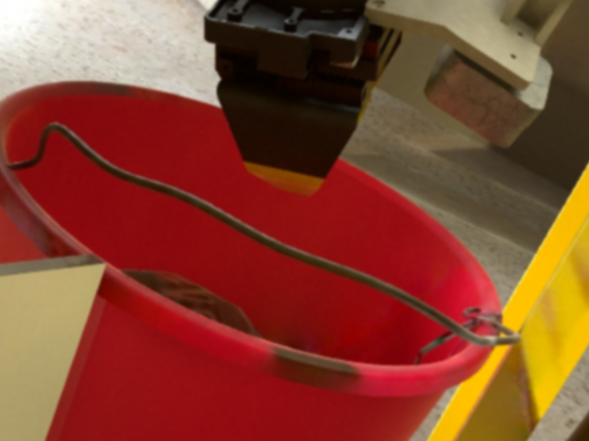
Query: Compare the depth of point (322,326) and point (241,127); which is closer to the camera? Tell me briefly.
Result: point (241,127)
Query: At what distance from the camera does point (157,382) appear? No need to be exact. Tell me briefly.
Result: Maybe 0.41 metres.
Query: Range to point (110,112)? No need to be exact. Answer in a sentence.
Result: That's 0.59 metres.
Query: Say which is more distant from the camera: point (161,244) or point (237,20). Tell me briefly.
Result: Point (161,244), by depth.
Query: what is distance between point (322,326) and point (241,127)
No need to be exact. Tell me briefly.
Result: Estimated: 0.23 metres.
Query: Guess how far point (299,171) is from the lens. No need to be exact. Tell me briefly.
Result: 0.44 metres from the camera.
